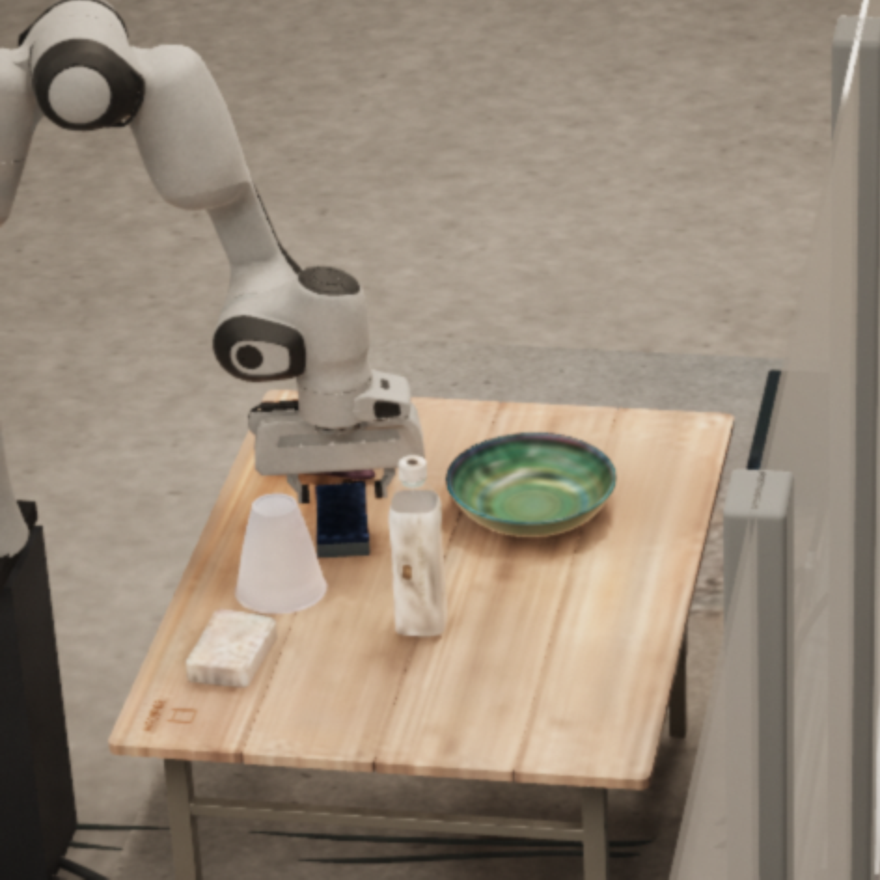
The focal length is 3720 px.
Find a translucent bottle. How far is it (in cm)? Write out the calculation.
Location: (427, 608)
Edge pixels: (391, 558), (443, 555)
Size in the image = sqrt((443 - 391)^2 + (558 - 555)^2) = 52 px
True size ≈ 5.9 cm
Distance from the camera = focal length * true size / size in the image = 3720 * 5.9 / 52 = 422.1 cm
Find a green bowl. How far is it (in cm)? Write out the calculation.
Location: (515, 498)
Edge pixels: (447, 484), (614, 484)
Size in the image = 614 - 447 = 167 px
True size ≈ 20.0 cm
Distance from the camera = focal length * true size / size in the image = 3720 * 20.0 / 167 = 445.5 cm
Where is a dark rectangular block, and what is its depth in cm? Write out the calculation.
Location: (340, 530)
Edge pixels: (317, 521), (367, 519)
Size in the image = sqrt((367 - 317)^2 + (521 - 519)^2) = 50 px
True size ≈ 5.9 cm
Distance from the camera = focal length * true size / size in the image = 3720 * 5.9 / 50 = 439.0 cm
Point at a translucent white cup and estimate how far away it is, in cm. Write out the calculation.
Location: (280, 563)
Edge pixels: (280, 494), (280, 613)
Size in the image = 613 - 494 = 119 px
True size ≈ 13.7 cm
Distance from the camera = focal length * true size / size in the image = 3720 * 13.7 / 119 = 428.3 cm
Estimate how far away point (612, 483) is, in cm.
442.7
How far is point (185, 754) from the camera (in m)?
4.056
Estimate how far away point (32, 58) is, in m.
4.106
